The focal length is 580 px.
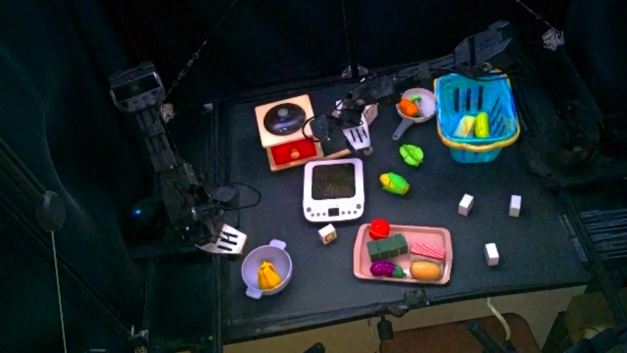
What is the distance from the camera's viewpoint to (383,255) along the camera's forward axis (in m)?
1.36

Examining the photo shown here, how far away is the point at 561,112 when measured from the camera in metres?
1.31

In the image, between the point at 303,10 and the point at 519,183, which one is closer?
the point at 519,183

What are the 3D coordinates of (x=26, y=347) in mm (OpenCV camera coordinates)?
(-495, 296, 1006)

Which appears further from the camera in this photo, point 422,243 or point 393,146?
point 393,146

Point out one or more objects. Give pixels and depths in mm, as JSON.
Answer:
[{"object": "light wooden box", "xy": [286, 150], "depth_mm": 1548}, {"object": "white stove", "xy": [343, 179], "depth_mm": 1499}]

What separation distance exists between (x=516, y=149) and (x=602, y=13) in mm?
388

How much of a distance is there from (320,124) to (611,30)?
2.449 feet

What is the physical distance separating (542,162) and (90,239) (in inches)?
41.67

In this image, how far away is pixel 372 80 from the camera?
134.5cm

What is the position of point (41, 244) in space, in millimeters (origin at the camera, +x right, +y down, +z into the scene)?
(-441, 110, 943)

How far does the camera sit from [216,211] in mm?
1222

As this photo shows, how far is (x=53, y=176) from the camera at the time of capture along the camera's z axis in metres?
1.06

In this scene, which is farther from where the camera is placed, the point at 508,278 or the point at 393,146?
the point at 393,146

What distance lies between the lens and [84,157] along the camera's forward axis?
1364mm

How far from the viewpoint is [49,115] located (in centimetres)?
124.8

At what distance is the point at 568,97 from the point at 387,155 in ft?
1.54

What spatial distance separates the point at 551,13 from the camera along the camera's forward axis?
166.4cm
